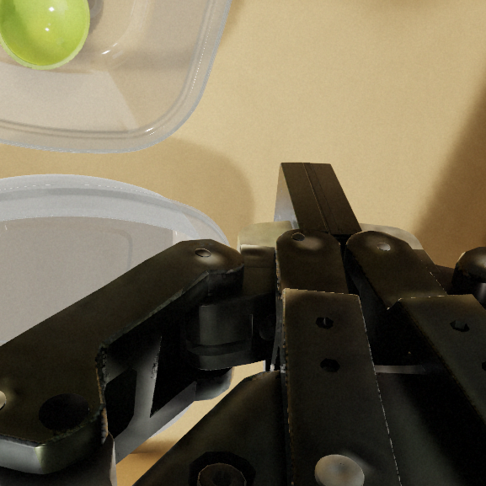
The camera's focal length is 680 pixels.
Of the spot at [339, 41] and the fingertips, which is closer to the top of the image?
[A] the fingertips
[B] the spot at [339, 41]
[B] the spot at [339, 41]
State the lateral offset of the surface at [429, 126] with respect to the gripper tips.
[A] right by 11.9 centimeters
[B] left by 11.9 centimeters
[A] right by 11.9 centimeters
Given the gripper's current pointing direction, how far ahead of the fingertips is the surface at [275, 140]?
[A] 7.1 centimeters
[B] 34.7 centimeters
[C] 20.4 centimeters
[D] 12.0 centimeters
[C] 20.4 centimeters
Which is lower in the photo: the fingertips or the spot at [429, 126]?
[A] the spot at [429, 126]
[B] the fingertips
[B] the fingertips
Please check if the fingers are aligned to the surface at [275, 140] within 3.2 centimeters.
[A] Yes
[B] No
[B] No
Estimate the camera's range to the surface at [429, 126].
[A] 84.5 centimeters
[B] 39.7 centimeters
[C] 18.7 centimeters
[B] 39.7 centimeters
